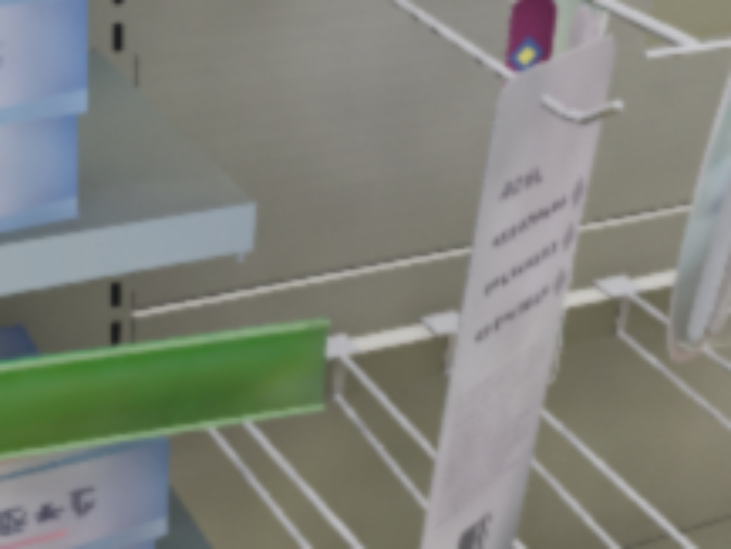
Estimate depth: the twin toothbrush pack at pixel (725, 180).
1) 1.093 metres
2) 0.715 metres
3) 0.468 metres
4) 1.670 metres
2
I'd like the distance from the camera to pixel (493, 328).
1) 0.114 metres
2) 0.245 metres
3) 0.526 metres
3
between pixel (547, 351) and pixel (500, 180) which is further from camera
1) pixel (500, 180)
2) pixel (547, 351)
2
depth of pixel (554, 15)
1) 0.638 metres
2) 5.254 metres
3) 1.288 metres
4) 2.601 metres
1
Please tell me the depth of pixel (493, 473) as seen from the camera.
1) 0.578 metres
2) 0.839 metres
1
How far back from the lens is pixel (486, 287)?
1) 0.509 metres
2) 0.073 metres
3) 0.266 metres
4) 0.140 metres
1
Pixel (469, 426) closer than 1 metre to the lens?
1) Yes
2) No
1
